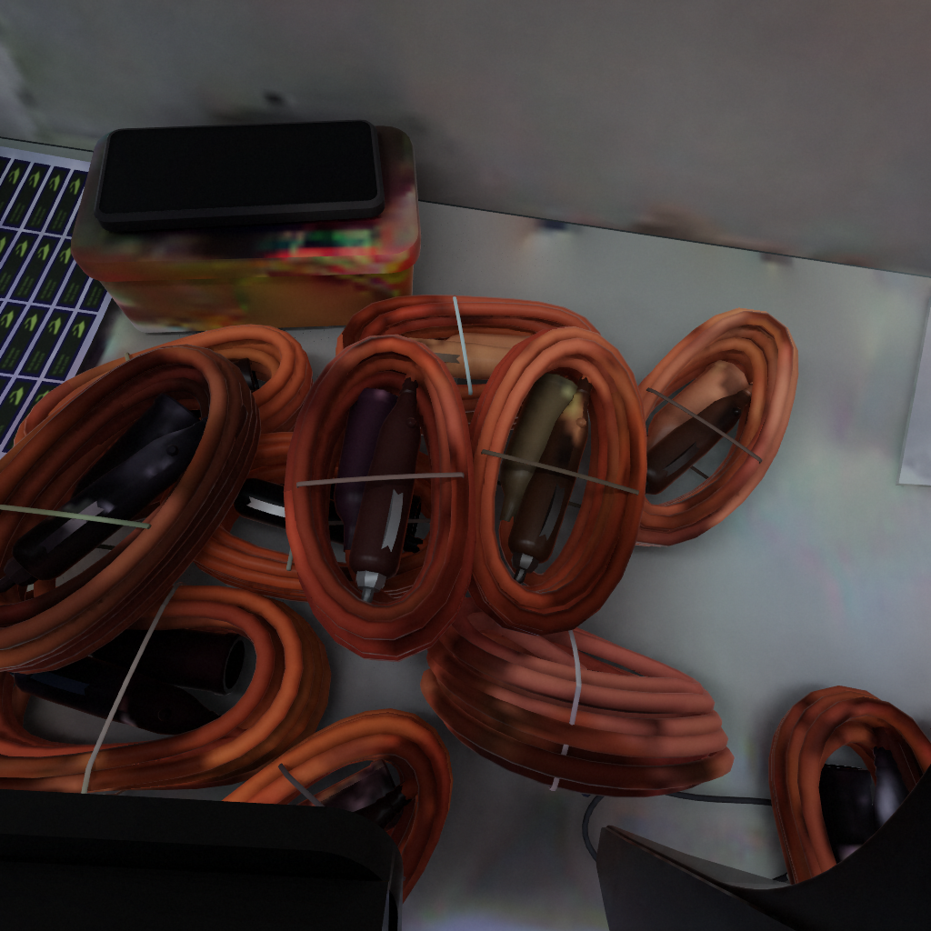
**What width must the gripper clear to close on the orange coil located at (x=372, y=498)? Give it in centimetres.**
~7.6 centimetres

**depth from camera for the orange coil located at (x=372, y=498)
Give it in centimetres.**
~25.0 centimetres

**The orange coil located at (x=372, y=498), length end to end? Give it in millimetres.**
~137 millimetres

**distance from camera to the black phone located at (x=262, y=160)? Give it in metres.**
~0.335 metres

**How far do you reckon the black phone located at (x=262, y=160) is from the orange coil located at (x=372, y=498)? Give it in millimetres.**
~211 millimetres

